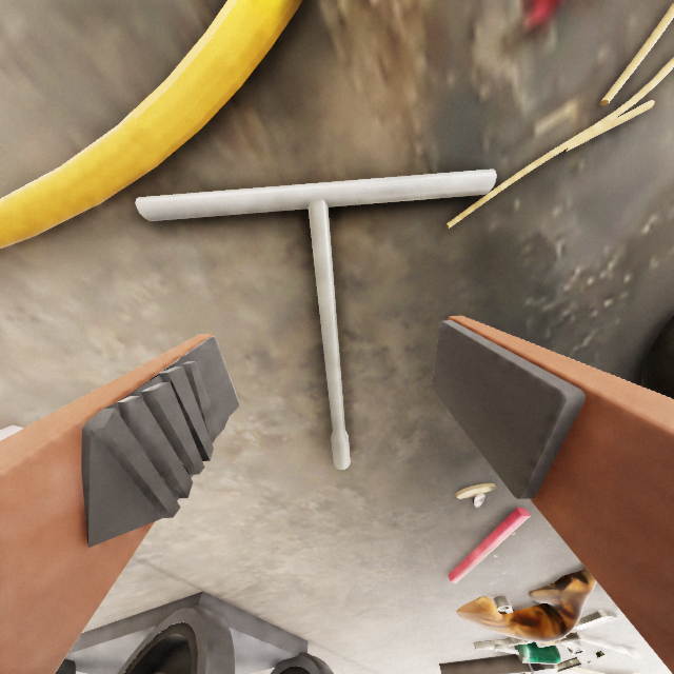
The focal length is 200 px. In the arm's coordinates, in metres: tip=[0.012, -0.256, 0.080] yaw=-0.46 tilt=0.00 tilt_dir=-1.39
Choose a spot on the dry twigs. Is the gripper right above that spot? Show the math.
Dry twigs: pixel (637, 111)
Spot straight below the gripper: (332, 315)
Error right in the picture ≈ 0.151 m
Error up in the picture ≈ 0.086 m
Picture right, in the arm's axes = (cos(yaw), sin(yaw)) = (cos(-0.46), sin(-0.46)) = (0.896, -0.444)
Picture up, in the arm's axes = (-sin(yaw), cos(yaw)) = (0.444, 0.896)
Move = error right × picture right + error up × picture up = 0.151 × (0.896, -0.444) + 0.086 × (0.444, 0.896) = (0.173, 0.010) m
Target = tip + move = (0.012, -0.256) + (0.173, 0.010) = (0.185, -0.246) m
Distance to move = √(0.173² + 0.010²) = 0.173 m
Lined up (within 0.02 m)? 0.173 ≥ 0.02, so no
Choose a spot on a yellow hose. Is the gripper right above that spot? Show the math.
Yellow hose: pixel (159, 115)
Spot straight below the gripper: (332, 315)
Error right in the picture ≈ -0.064 m
Error up in the picture ≈ 0.090 m
Picture right, in the arm's axes = (cos(yaw), sin(yaw)) = (cos(-0.46), sin(-0.46)) = (0.896, -0.444)
Picture up, in the arm's axes = (-sin(yaw), cos(yaw)) = (0.444, 0.896)
Move = error right × picture right + error up × picture up = -0.064 × (0.896, -0.444) + 0.090 × (0.444, 0.896) = (-0.017, 0.109) m
Target = tip + move = (0.012, -0.256) + (-0.017, 0.109) = (-0.005, -0.147) m
Distance to move = √((-0.017)² + 0.109²) = 0.110 m
Lined up (within 0.02 m)? 0.110 ≥ 0.02, so no
